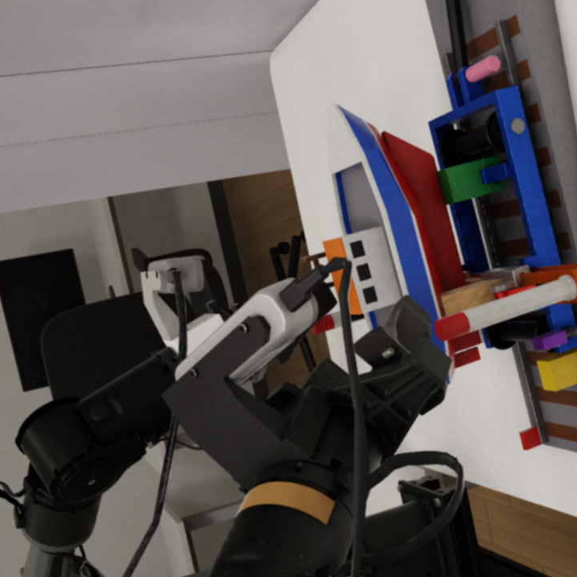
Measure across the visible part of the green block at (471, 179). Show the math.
Real span ≈ 2.8 cm
Edge pixels: (467, 162), (476, 197)
Span in pixels = √((476 - 467)² + (197 - 162)²) = 36 px
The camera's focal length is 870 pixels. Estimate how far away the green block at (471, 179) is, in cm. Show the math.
Depth = focal length · real span / span in pixels = 870 · 2.8 / 36 = 67.7 cm
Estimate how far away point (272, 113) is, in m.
1.74
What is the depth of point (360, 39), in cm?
99.8
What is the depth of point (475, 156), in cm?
76.7
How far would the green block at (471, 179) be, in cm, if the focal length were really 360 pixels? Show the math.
Depth = focal length · real span / span in pixels = 360 · 2.8 / 36 = 28.0 cm
